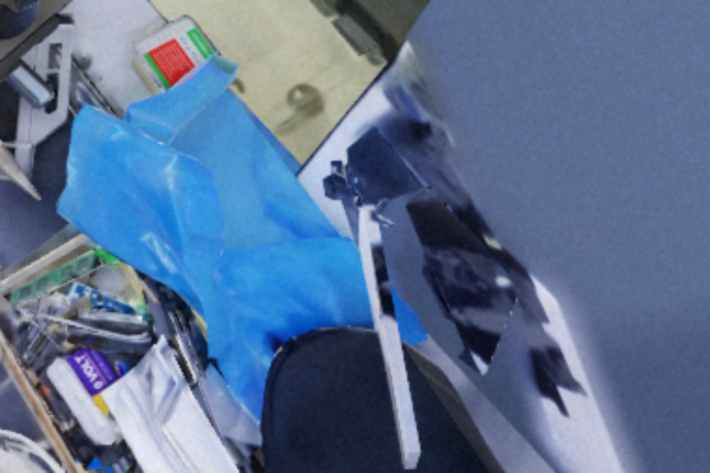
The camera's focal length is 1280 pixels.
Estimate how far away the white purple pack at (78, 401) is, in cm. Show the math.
Physical size: about 7.1 cm
Edges: (50, 366), (111, 442)
Size in pixels = sqrt((111 - 50)^2 + (442 - 366)^2) = 97 px
Depth = focal length * physical size / size in pixels = 1280 * 7.1 / 97 = 93.7 cm
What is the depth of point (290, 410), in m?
0.87
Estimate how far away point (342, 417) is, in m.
0.86
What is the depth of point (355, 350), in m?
0.90
